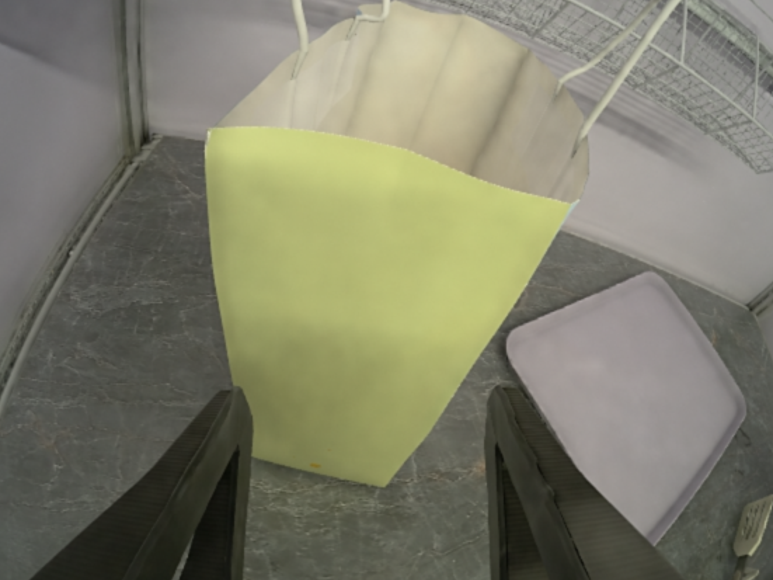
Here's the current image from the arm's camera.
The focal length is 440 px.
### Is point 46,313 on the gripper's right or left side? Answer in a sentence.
The lateral correction needed for point 46,313 is to the left.

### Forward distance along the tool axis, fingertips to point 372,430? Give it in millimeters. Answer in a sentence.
Ignoring sideways offset, point 372,430 is ahead of the fingertips along the tool axis by 81 mm.

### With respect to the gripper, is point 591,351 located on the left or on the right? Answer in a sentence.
Relative to the gripper, point 591,351 is on the right.

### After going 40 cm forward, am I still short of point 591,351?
no

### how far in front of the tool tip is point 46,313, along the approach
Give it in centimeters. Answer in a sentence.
In the pointing direction, the distance still to close between the jaws and point 46,313 is 21 cm.

